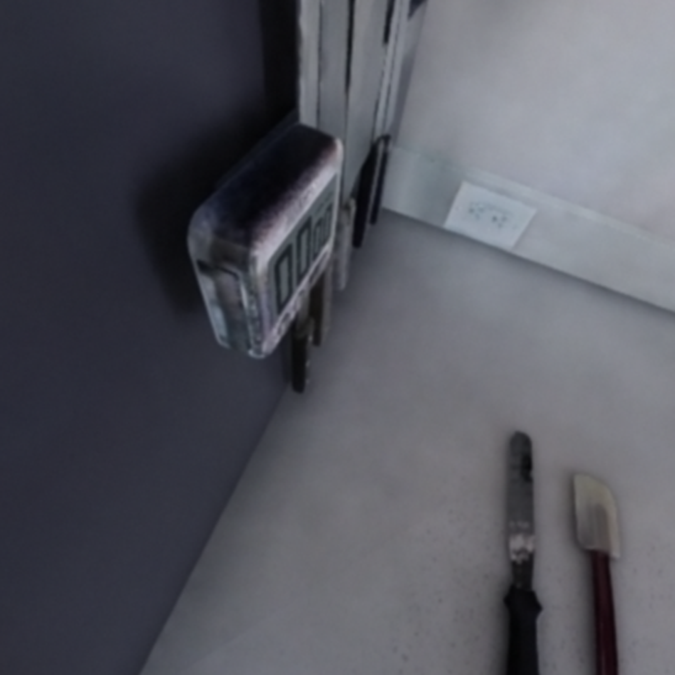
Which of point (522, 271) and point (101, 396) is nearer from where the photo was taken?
point (101, 396)

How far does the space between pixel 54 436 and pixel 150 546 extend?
4.92 inches

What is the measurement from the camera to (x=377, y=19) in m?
0.210

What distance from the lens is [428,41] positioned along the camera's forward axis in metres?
0.422

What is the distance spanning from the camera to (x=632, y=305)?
1.687 ft

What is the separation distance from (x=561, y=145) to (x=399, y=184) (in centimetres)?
22.9

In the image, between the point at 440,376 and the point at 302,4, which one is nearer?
the point at 302,4

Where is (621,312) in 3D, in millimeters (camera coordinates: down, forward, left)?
(-41, 503, -475)

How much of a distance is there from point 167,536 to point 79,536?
0.298 feet

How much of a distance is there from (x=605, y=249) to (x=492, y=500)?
1.412 feet

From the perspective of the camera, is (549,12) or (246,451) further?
(549,12)

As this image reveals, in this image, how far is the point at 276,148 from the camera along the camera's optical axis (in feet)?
0.425

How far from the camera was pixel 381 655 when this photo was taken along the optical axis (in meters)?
0.269

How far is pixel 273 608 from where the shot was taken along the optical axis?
11.29 inches

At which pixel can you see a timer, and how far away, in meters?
(280,223), 0.115 meters

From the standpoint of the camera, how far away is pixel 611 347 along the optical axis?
46.1 centimetres

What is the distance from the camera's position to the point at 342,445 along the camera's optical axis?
1.190ft

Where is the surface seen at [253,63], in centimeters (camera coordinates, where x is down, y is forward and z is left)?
(-10.4, 14.5, 2.8)

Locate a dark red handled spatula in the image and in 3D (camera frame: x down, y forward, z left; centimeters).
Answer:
(588, 502), at (17.8, 32.8, -27.4)
